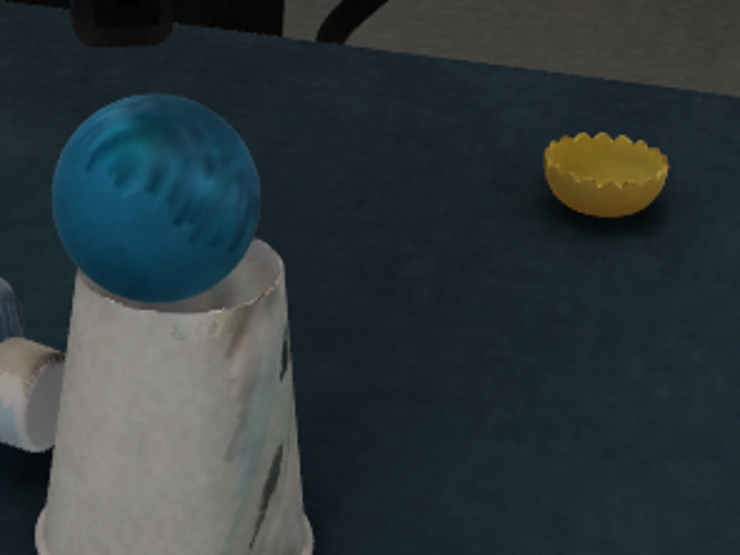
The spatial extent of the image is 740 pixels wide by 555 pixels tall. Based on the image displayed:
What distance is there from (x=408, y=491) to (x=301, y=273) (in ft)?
0.454

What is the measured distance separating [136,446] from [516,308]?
211 millimetres

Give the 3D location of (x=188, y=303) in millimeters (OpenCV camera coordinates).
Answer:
(-45, 7, 481)

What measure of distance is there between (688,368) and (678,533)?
0.097 metres

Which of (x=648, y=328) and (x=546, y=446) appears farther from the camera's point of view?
(x=648, y=328)

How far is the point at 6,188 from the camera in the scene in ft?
2.360

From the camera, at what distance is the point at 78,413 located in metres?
0.486

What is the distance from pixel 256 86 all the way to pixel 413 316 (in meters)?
0.209

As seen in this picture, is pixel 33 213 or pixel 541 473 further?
pixel 33 213

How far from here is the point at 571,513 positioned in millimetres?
547

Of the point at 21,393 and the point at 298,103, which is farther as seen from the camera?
the point at 298,103

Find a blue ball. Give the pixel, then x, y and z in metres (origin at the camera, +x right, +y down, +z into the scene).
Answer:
(163, 196), at (-0.048, -0.019, 0.453)

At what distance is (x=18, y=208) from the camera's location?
0.705 m

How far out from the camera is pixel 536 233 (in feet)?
2.329

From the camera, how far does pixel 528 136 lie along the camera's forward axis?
791mm

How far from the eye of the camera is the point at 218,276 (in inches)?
18.56

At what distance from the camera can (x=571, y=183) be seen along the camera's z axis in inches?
28.04

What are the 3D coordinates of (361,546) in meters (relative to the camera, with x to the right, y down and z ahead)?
(-0.002, 0.074, 0.526)
